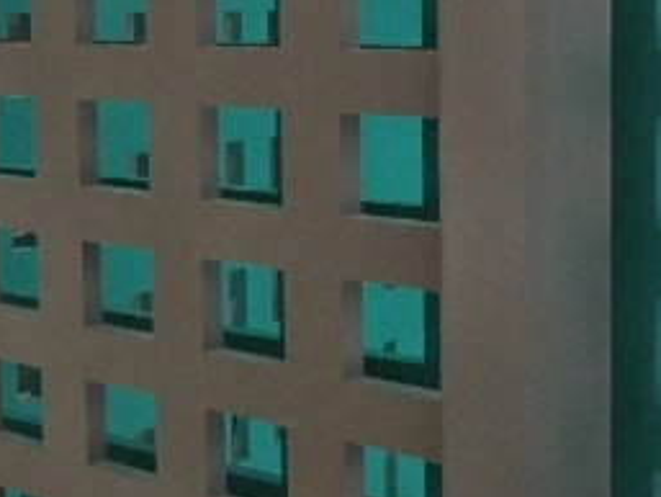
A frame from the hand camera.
Operator: What's the depth of the spot at [304, 199] in this frame in cm? Use a full sentence.
Robot: The spot at [304, 199] lies at roughly 10.9 centimetres from the camera.
Operator: Work out how far the spot at [106, 235] is from the camera's viewpoint. [cm] Use a full sentence.
Robot: The spot at [106, 235] appears at a camera distance of 12.5 centimetres.
Operator: whats closer to the camera the spot at [124, 421] or the spot at [541, 65]
Use a full sentence.
Robot: Looking at the spot at [124, 421] and the spot at [541, 65], the camera sits closer to the spot at [541, 65].
Operator: Depth to the spot at [533, 444], please. [cm] Use a full sentence.
Robot: The photo places the spot at [533, 444] at a depth of 8.4 centimetres.
